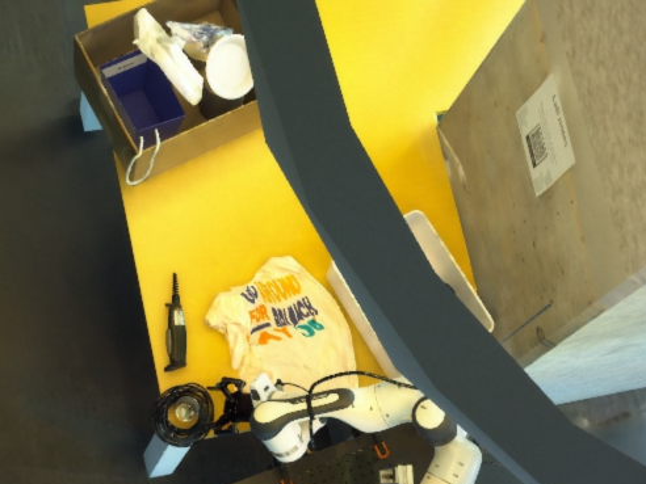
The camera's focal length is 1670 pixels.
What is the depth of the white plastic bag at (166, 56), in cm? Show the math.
Actual span ≈ 26.5 cm
Opposite edges: (133, 20), (202, 94)
Span in the image = √((202 − 133)² + (94 − 20)²) = 101 px
Distance from the camera = focal length × actual span ÷ span in the image = 1670 × 26.5 ÷ 101 = 438.2 cm
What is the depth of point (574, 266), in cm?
384.4
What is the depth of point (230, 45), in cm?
440.6
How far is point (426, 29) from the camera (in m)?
4.753
